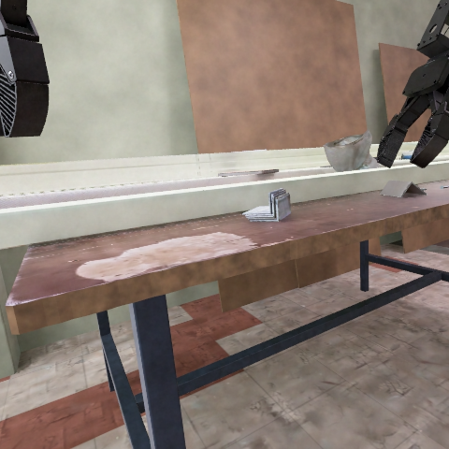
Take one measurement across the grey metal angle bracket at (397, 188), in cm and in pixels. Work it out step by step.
Real size ≈ 6.2 cm
Endpoints: (382, 188), (421, 188)
Size in pixels = 421 - 382 = 39 px
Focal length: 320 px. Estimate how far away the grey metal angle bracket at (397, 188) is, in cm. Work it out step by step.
Distance from the camera = focal length * real size / size in pixels = 320 * 6.2 / 39 = 50.9 cm
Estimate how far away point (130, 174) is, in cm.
81.6
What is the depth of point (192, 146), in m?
2.043
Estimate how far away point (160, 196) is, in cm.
40.3
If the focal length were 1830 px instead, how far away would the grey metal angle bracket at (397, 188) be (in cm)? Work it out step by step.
Distance from the camera = focal length * real size / size in pixels = 1830 * 6.2 / 39 = 290.9 cm
